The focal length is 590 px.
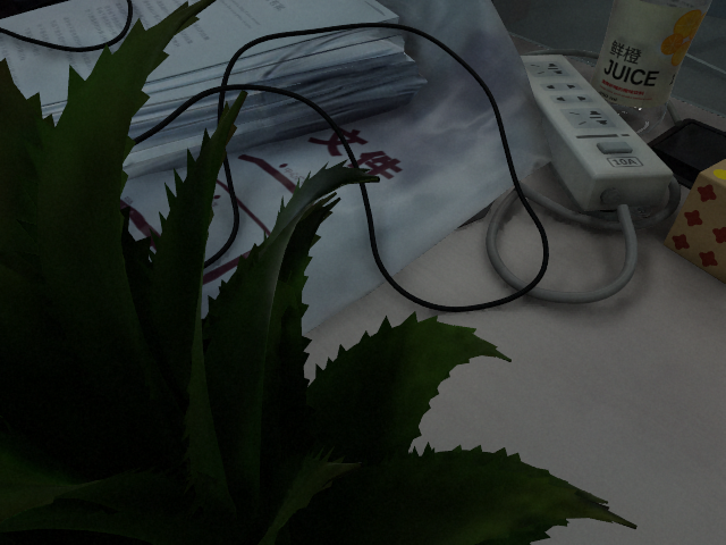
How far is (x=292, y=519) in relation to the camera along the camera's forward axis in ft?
0.242

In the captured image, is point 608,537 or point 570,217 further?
point 570,217

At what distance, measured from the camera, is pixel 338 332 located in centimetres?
32.6

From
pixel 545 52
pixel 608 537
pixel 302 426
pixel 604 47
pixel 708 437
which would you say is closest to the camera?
pixel 302 426

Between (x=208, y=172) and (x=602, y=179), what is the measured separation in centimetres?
36.7

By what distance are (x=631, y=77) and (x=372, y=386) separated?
451mm

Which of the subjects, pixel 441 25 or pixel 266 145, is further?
pixel 441 25

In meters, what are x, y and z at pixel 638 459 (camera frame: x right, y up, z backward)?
(0.128, -0.087, -0.276)

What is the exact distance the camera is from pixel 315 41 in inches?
16.41

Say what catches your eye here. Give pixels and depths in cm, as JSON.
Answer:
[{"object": "black cable", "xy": [373, 242], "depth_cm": 33.8}, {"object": "pineapple", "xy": [161, 380], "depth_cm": 4.1}]

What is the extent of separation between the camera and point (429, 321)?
7.7 cm

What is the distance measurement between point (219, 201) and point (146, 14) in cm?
19.7

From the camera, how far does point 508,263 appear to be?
0.369 m

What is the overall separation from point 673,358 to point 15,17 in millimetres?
507

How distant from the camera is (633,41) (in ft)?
1.421

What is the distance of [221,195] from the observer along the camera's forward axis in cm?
35.9

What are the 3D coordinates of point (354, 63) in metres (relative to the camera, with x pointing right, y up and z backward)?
(-0.006, 0.142, -0.401)

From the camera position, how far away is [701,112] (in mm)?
514
